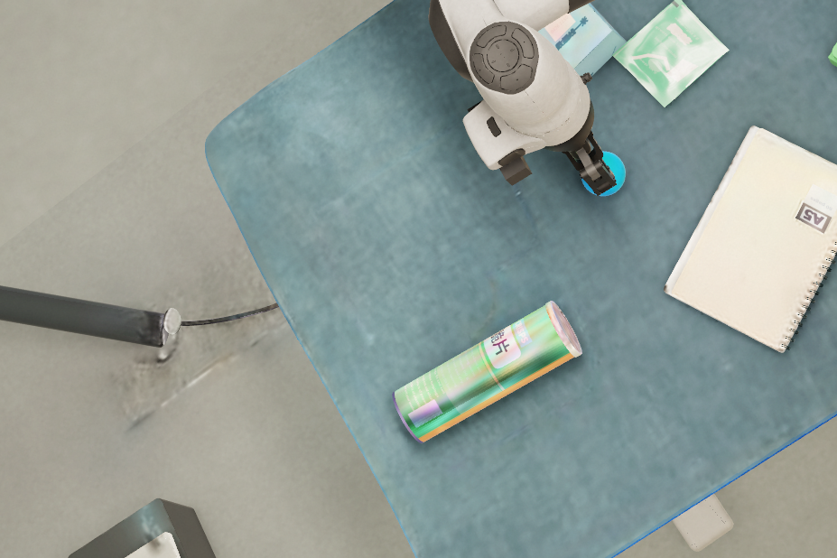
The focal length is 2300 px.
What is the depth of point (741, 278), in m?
2.551
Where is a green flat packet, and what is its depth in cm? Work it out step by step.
Location: (648, 57)
Opposite edges: (638, 81), (703, 23)
Apparent size = √((703 - 638)² + (81 - 23)²) = 87 px
Real size ≈ 9.8 cm
Depth = focal length × real size / apparent size = 2300 × 9.8 / 87 = 259.1 cm
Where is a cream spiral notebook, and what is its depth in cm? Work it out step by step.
Location: (733, 255)
Opposite edges: (724, 323), (813, 153)
Apparent size = √((813 - 724)² + (323 - 153)²) = 192 px
Real size ≈ 21.3 cm
Depth = focal length × real size / apparent size = 2300 × 21.3 / 192 = 255.2 cm
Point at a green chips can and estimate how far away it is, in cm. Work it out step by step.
Location: (423, 414)
Opposite edges: (402, 420), (556, 332)
Apparent size = √((556 - 402)² + (420 - 332)²) = 177 px
Real size ≈ 20.1 cm
Depth = focal length × real size / apparent size = 2300 × 20.1 / 177 = 261.2 cm
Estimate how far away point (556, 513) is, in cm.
257.8
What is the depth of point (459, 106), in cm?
270.5
